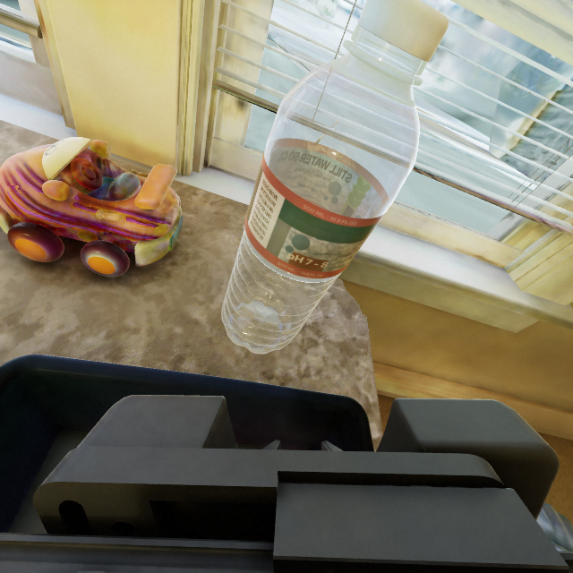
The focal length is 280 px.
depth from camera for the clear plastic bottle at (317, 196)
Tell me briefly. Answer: That's 4.2 inches.
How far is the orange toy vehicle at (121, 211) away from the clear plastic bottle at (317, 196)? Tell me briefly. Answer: I'd say 6.0 inches.
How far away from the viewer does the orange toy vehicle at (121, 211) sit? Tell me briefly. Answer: I'd estimate 7.6 inches.
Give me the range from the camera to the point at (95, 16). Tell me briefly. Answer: That's 10.9 inches.
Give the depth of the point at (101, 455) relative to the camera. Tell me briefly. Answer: That's 1.5 inches.
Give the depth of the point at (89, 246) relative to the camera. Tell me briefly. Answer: Looks like 7.4 inches.
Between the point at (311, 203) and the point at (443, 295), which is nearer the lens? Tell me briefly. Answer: The closer one is the point at (311, 203).
